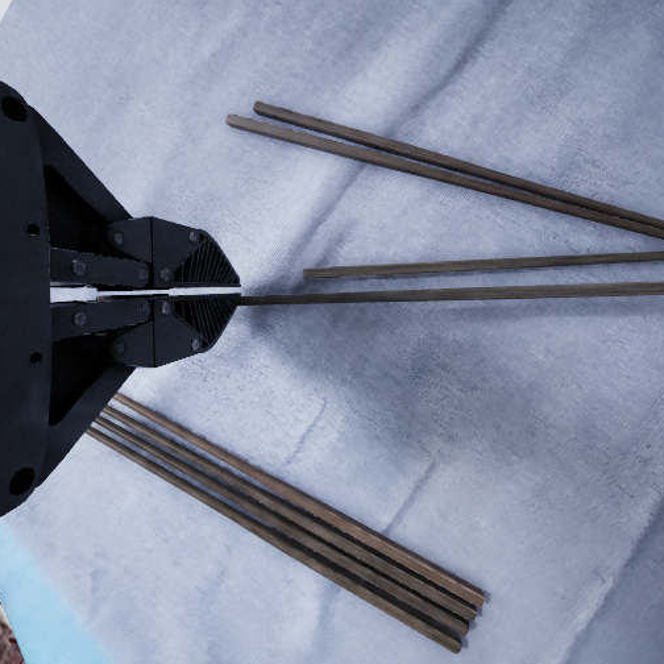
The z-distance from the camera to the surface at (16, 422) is 72 millimetres.
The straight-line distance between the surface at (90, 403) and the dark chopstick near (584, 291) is 192 millimetres.
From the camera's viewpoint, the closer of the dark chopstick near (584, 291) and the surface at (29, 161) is the surface at (29, 161).
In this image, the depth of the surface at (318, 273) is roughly 203 millimetres.
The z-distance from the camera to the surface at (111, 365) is 119 millimetres.
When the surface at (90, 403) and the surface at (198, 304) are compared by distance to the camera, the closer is the surface at (90, 403).
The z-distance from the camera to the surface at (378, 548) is 218 millimetres.
